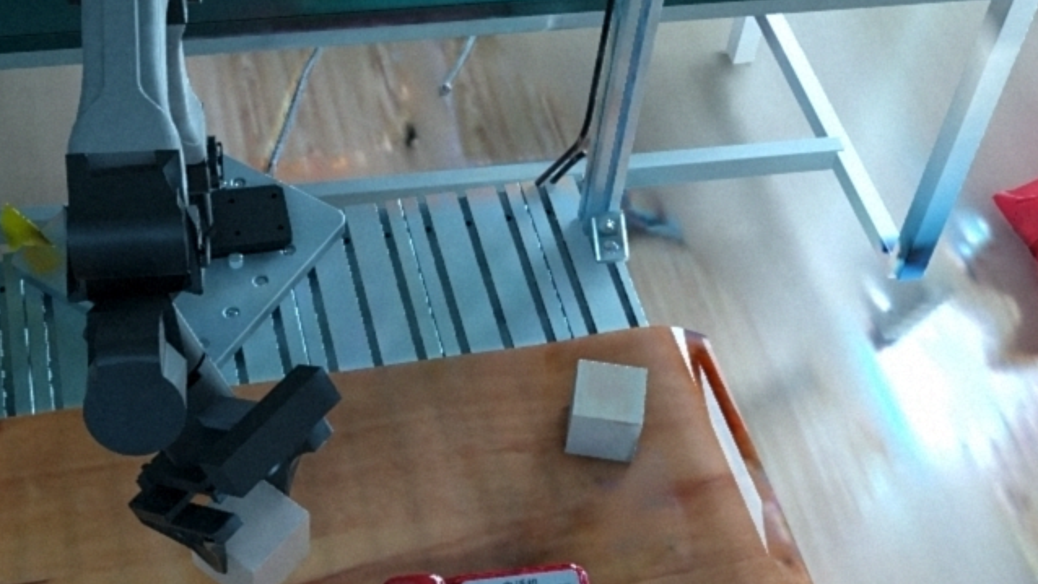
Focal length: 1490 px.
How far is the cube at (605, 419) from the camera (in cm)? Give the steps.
Physical size ≈ 8.0 cm
Opposite edges: (600, 456), (613, 364)
Size in pixels = sqrt((613 - 600)^2 + (456 - 364)^2) = 93 px
Distance = focal length * physical size / size in pixels = 1490 * 8.0 / 93 = 128.2 cm
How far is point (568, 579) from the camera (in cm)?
113.7
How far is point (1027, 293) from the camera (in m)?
2.419
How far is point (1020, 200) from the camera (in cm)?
250.9
